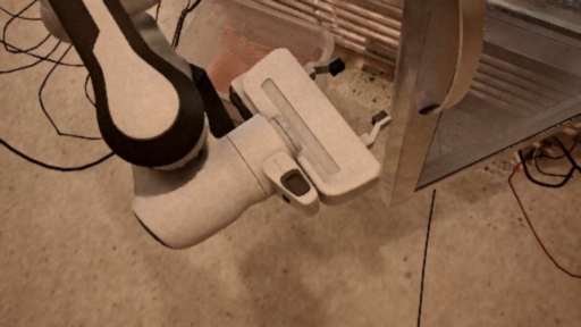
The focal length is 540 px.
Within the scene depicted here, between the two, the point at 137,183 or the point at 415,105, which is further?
the point at 415,105

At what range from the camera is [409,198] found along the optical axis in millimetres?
1209

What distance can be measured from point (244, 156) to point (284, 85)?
0.350 feet

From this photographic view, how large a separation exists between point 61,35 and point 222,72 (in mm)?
863

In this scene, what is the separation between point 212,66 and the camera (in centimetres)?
182.1

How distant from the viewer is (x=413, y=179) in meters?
1.079

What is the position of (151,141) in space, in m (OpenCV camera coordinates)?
(-0.127, -0.020, 0.498)

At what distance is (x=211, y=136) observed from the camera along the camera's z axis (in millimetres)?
609

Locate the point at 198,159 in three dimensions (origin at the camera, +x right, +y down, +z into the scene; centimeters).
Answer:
(-10.2, -0.4, 59.8)

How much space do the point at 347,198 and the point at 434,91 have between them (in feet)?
0.673

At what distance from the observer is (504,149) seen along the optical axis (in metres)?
1.187

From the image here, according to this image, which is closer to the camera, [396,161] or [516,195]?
[396,161]

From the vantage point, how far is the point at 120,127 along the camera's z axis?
49.7 centimetres

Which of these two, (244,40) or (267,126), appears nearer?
(267,126)

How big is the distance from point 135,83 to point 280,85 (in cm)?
19.0

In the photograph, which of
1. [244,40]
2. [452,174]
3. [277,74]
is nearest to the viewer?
[277,74]

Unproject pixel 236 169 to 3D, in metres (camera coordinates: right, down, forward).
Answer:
(-0.058, 0.007, 0.584)

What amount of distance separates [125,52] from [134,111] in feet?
0.206

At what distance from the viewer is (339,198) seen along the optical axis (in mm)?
595

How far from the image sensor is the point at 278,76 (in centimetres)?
64.1

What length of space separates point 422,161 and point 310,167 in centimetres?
45.3

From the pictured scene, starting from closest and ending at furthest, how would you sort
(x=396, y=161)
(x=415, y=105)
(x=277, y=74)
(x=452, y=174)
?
(x=277, y=74), (x=415, y=105), (x=396, y=161), (x=452, y=174)

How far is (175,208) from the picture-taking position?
0.576 m
